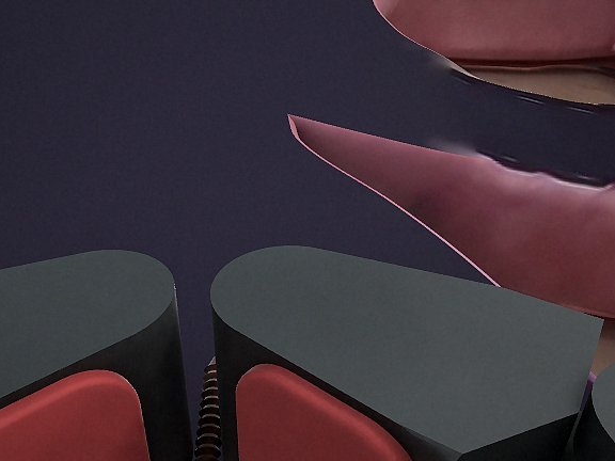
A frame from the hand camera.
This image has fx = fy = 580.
**What distance separates the surface at (x=515, y=274) from the surface at (x=346, y=457)?**
24.5 cm

**Depth of the surface at (x=391, y=92) from the viewer?**
31.6 cm

**How far from the camera would you say the surface at (x=346, y=457) is?**
7.3 cm

**Please compare the surface at (x=133, y=406) and the surface at (x=136, y=249) and say which is nearer to the camera.**
the surface at (x=133, y=406)

**In this photo, does the surface at (x=564, y=228) lie less than 50 cm from the point the shot was taken from? Answer yes or no.**
yes

